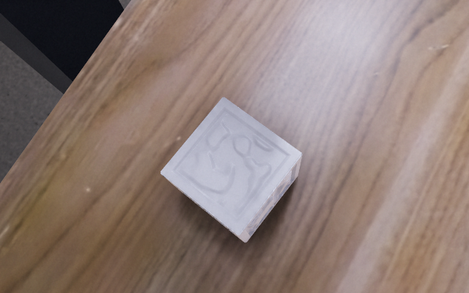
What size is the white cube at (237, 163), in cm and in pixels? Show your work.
True size ≈ 5.2 cm
Endpoints: (202, 208), (266, 128)
Size in pixels = sqrt((266 - 202)^2 + (208 - 128)^2) = 102 px
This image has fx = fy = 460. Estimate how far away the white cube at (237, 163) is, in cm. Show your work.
Depth = focal length * true size / size in pixels = 460 * 5.2 / 102 = 23.5 cm
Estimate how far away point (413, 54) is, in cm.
29.6
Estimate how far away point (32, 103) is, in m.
1.28
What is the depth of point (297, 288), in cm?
26.5
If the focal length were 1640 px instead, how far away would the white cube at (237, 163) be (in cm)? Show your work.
Depth = focal length * true size / size in pixels = 1640 * 5.2 / 102 = 83.6 cm
